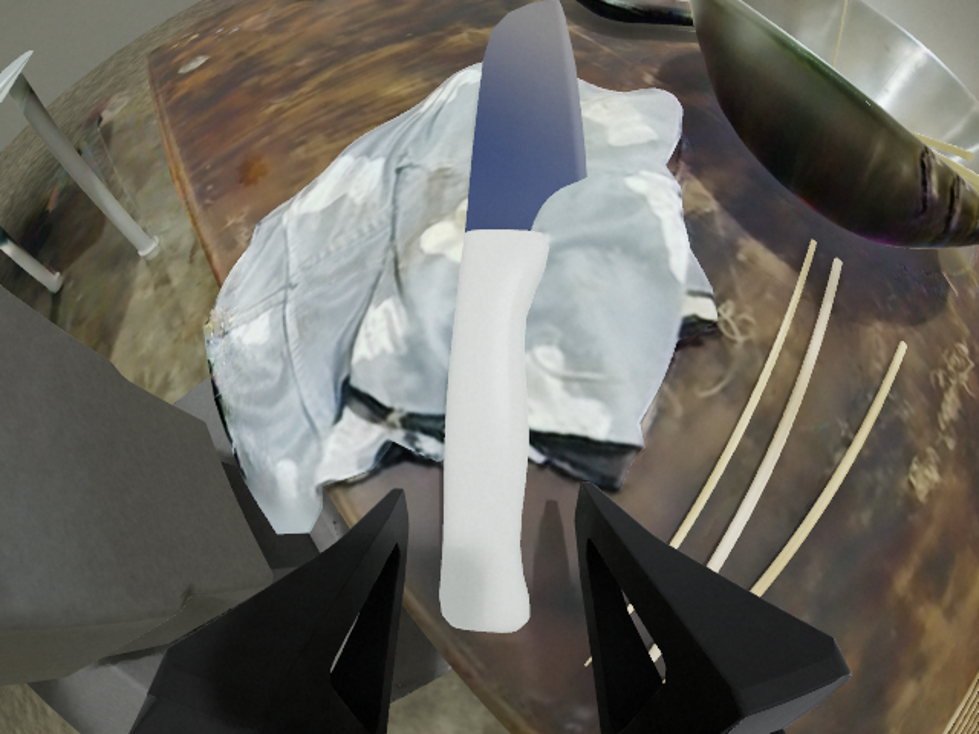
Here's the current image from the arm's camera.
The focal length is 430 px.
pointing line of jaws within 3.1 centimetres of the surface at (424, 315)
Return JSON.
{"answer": false}
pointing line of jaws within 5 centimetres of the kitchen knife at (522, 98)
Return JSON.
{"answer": false}
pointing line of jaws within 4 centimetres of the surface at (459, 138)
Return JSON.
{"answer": false}
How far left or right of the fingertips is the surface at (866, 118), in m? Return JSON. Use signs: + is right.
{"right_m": 0.131}
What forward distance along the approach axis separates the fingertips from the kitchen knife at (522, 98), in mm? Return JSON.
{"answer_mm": 91}
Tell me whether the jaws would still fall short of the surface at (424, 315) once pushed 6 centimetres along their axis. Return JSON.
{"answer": false}
